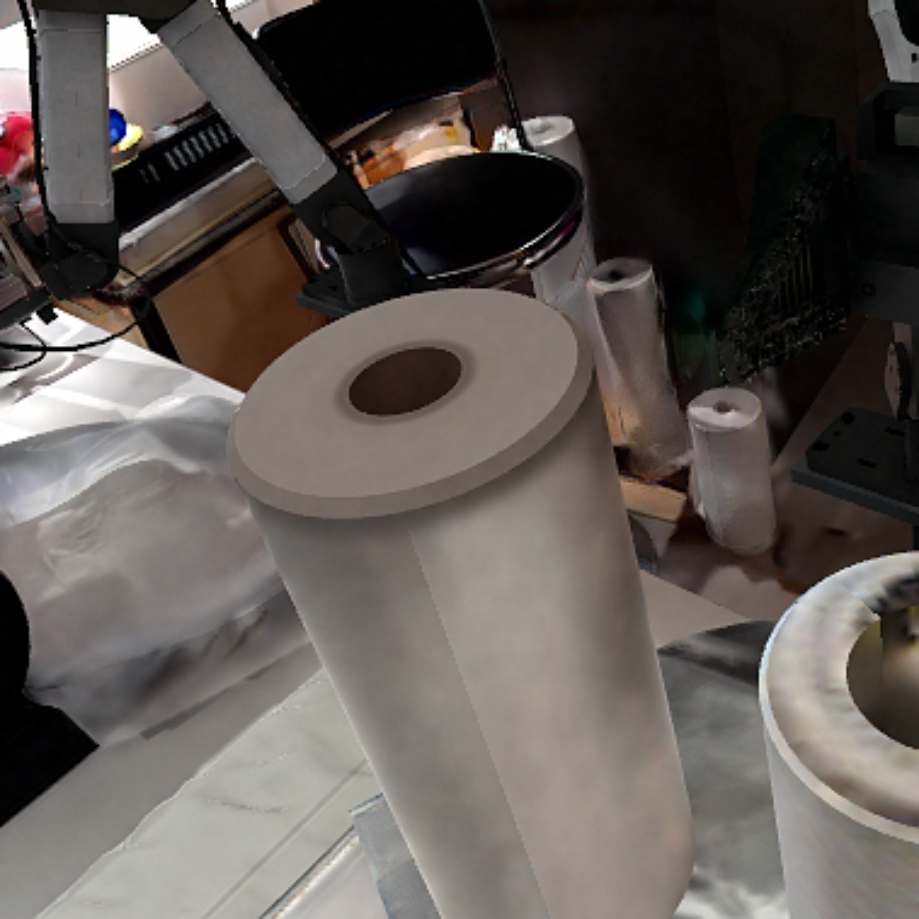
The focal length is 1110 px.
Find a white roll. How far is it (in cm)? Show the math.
Location: (629, 364)
Edge pixels: (617, 257), (655, 445)
Size in pixels = √((655 − 617)² + (445 − 257)²) = 192 px
Actual size ≈ 36.6 cm
Depth = focal length × actual size ÷ size in pixels = 1110 × 36.6 ÷ 192 = 211.6 cm
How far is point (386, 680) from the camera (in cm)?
33.9
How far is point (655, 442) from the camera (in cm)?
207.7
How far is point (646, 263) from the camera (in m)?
1.934
